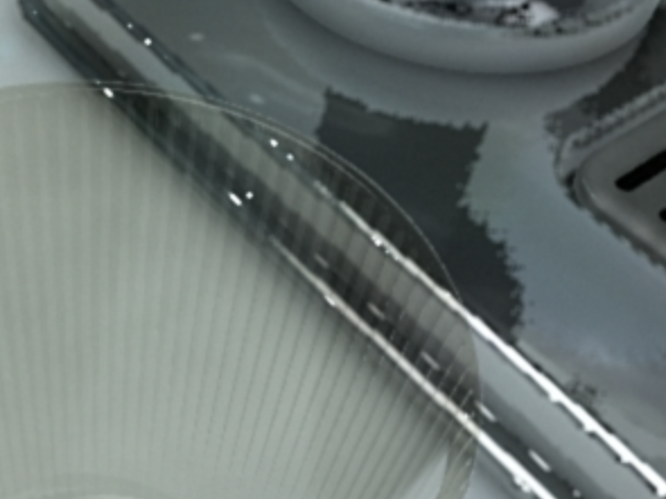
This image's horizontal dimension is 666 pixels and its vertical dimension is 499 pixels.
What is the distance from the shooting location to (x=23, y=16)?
313 mm

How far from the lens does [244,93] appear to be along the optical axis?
0.27m

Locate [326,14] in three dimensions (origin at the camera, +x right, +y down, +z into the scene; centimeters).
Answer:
(-0.3, -6.1, 29.3)

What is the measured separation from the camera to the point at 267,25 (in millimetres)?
292

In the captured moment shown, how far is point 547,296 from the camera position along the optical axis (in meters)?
0.24

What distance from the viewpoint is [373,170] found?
0.26 m

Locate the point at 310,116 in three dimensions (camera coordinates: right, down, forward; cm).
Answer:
(-0.6, -3.2, 27.0)

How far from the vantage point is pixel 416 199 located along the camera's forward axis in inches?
10.08

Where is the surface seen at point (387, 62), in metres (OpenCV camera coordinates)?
(0.013, -0.048, 0.289)

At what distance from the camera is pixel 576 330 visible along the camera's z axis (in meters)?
0.24

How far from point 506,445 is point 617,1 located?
4.79 inches

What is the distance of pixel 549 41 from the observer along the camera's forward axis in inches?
11.37

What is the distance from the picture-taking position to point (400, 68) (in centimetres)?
28.8
